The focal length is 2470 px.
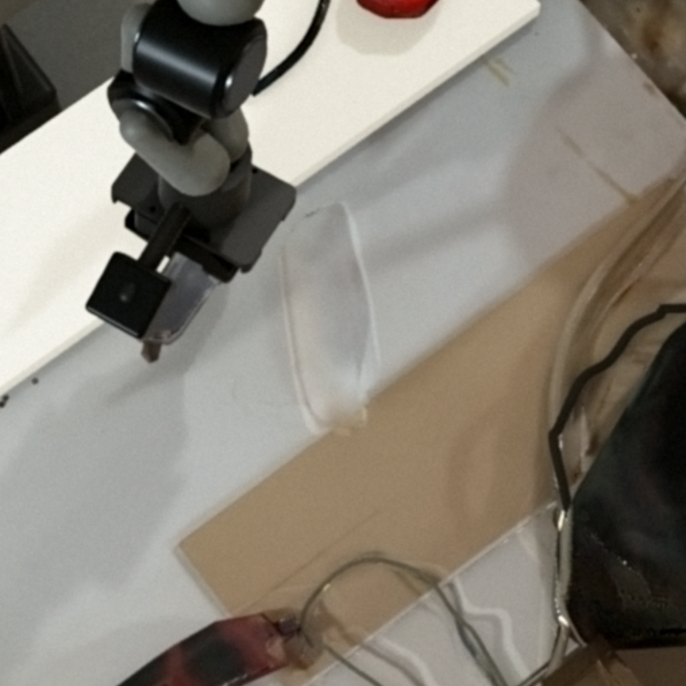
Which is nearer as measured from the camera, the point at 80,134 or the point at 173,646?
the point at 173,646

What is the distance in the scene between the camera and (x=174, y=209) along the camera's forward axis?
150.9cm

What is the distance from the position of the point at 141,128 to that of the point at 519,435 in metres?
0.376

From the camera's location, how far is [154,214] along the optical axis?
5.035 feet

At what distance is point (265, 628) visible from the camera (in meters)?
1.591

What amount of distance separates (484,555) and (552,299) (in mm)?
185

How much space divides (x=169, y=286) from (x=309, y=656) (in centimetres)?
28.1

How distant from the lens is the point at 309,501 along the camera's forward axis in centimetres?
165.0

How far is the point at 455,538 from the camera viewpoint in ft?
5.388

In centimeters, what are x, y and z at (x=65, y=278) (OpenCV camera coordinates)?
(-18.9, -4.4, 168.5)

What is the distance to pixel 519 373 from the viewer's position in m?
1.676

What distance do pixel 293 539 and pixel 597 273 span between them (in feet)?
0.895

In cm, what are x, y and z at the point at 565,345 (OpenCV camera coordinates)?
(14.9, 0.1, 166.3)

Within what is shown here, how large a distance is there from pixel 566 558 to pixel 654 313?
18.3 centimetres

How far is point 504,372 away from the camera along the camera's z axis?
1677mm

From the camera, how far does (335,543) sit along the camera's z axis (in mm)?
1642

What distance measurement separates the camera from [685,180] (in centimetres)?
169.9

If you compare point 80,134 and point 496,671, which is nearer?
point 496,671

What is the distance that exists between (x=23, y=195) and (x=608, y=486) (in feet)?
1.479

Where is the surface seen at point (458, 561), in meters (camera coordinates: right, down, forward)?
(0.076, 0.144, 1.638)
